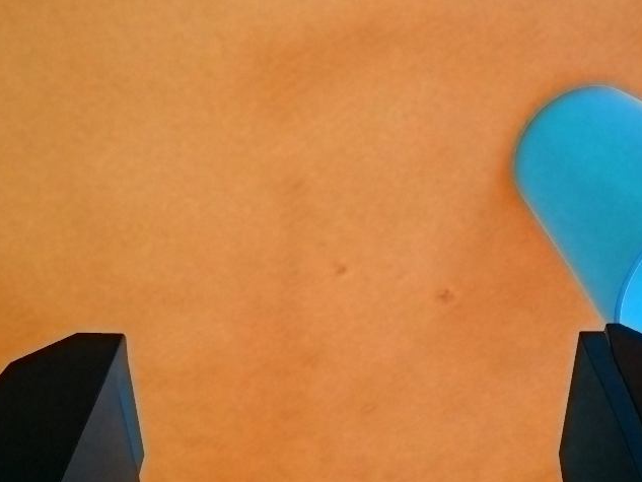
Can you tell how far point (366,389) is from the camera?
20.9 cm

Which of point (170,262) or point (437,312) is the shorter distance from the camera?
point (170,262)

In this picture, how far from the camera is point (174,159)?
16.1 cm

Let me check the distance from point (227,429) to point (437,312).
6.0 cm

Is point (502,450) less than 50 cm out from the lens?
yes

